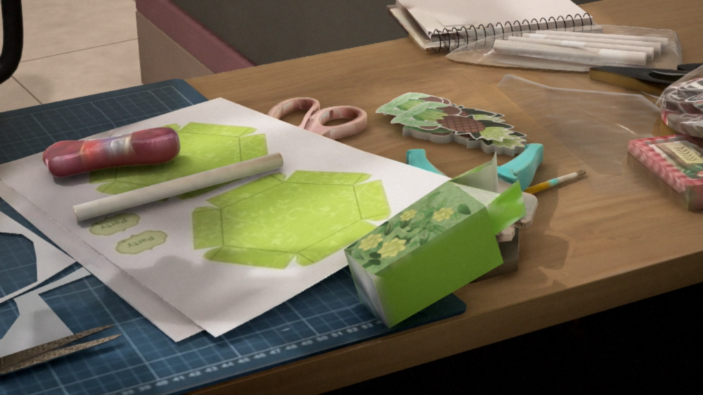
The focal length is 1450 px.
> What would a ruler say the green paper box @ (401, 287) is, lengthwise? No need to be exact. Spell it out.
twelve centimetres
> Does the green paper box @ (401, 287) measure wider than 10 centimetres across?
no
